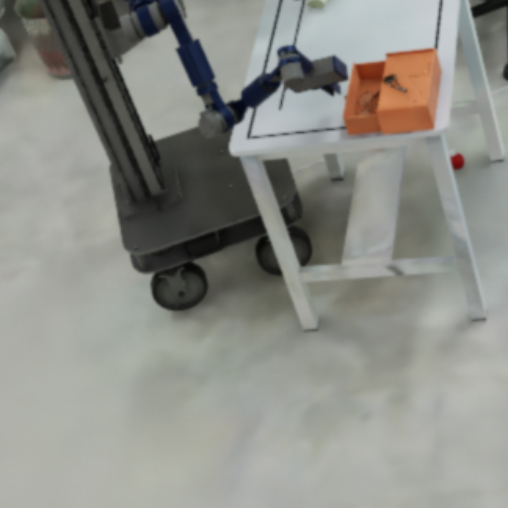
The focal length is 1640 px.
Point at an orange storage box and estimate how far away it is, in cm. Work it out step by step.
Position in the image: (384, 119)
Edge pixels: (344, 97), (438, 88)
Span in pixels = sqrt((438 - 344)**2 + (97 - 88)**2) = 94 px
Real span ~ 25.6 cm
Depth = focal length * real span / span in pixels = 1640 * 25.6 / 94 = 446.6 cm
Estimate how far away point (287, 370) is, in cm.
491.8
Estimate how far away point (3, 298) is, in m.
5.454
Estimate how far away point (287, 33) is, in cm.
483.9
